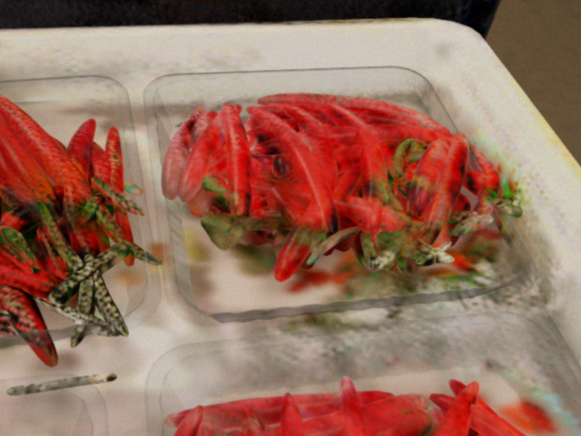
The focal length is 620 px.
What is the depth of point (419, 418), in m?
0.18
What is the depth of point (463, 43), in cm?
28.2
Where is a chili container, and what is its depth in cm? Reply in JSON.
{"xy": [253, 368], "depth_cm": 19.2}
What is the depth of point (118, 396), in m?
0.19
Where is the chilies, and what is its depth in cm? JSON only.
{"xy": [254, 181], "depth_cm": 22.7}
